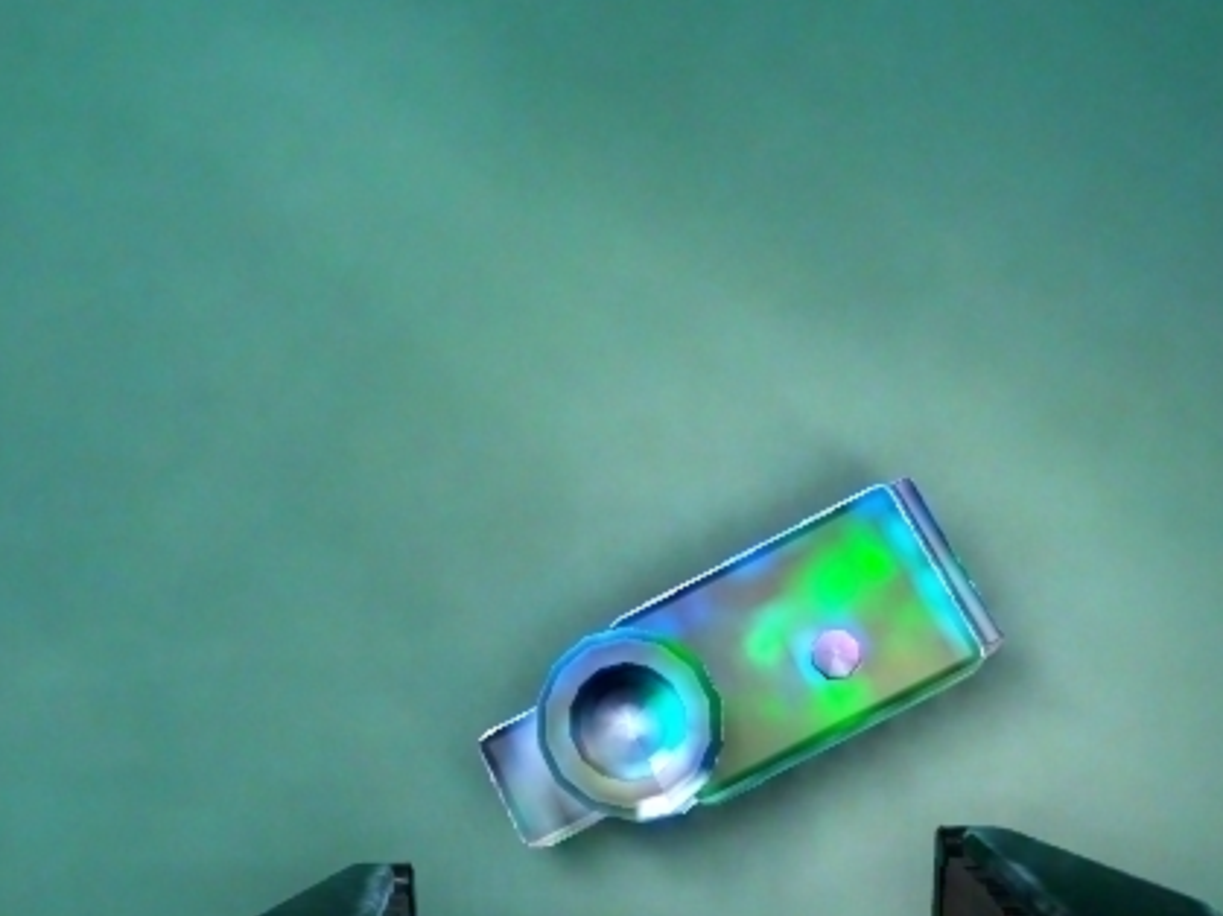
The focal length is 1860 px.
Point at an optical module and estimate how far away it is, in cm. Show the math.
Location: (719, 654)
Opposite edges: (500, 796), (960, 561)
Apparent span = sqrt((960 - 500)**2 + (796 - 561)**2) = 517 px
True span ~ 3.3 cm
Depth = focal length * true span / apparent span = 1860 * 3.3 / 517 = 11.9 cm
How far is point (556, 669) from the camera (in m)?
0.119
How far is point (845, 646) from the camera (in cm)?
11.6
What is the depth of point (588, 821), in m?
0.120
